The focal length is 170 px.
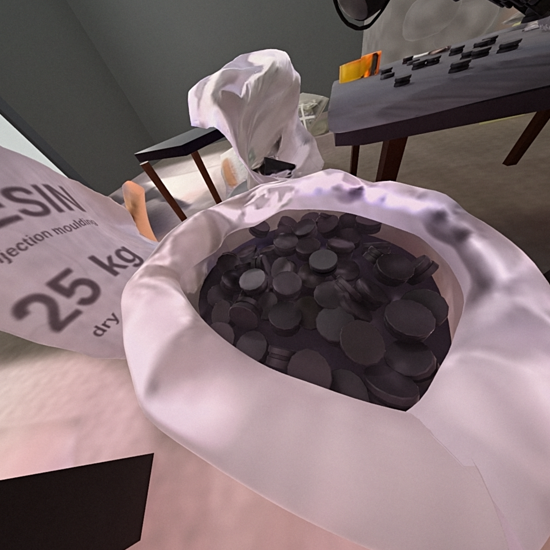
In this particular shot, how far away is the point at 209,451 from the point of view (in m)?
0.084

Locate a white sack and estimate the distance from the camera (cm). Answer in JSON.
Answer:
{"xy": [263, 126], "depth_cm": 49.4}

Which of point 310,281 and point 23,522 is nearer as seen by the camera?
point 310,281

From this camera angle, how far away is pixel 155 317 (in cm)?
12.8

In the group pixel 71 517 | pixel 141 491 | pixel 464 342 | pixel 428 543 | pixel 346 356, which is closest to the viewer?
pixel 428 543

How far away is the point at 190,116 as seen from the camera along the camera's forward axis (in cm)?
31.0

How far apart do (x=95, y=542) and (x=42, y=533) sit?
10.3 centimetres

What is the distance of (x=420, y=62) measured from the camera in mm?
493

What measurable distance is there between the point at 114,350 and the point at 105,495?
316 millimetres

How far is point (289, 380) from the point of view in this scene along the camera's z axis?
102 mm

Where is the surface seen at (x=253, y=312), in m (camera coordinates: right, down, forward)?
(-0.023, 0.039, 0.180)

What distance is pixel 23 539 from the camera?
25.7cm

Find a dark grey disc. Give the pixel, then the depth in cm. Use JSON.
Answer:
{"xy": [321, 267], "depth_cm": 20.2}

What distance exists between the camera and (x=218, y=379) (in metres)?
0.095

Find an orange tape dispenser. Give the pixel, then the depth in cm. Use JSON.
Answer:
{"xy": [352, 70], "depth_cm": 67.4}

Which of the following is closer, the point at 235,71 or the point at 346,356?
the point at 346,356

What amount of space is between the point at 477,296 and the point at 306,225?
18.5 cm

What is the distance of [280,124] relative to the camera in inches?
19.19

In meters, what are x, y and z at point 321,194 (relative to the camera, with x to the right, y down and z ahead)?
(0.062, -0.111, 0.232)

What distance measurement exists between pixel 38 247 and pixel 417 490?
1.494 feet
